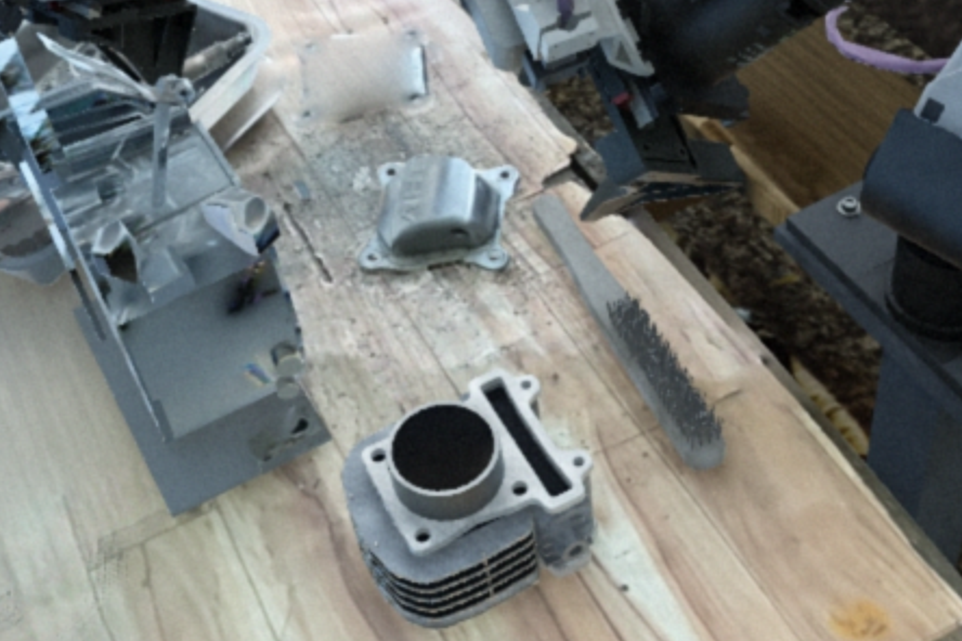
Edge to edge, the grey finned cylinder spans 128 millimeters.
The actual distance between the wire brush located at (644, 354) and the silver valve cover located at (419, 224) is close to 178 millimeters.
